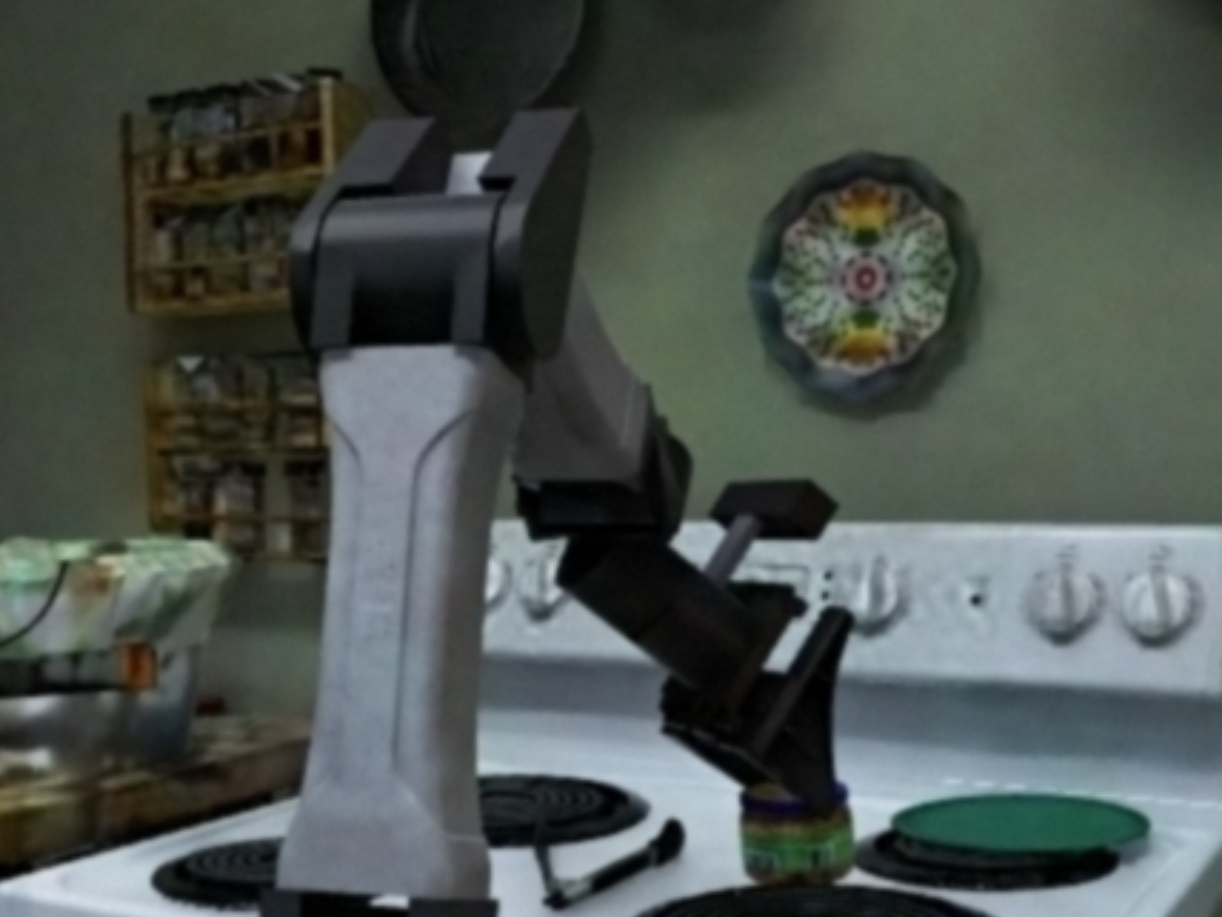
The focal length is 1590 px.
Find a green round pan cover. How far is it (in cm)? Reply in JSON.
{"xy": [1026, 821], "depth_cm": 124.0}
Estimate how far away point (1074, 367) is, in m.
1.388
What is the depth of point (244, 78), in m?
1.826
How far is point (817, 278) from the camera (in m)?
1.494
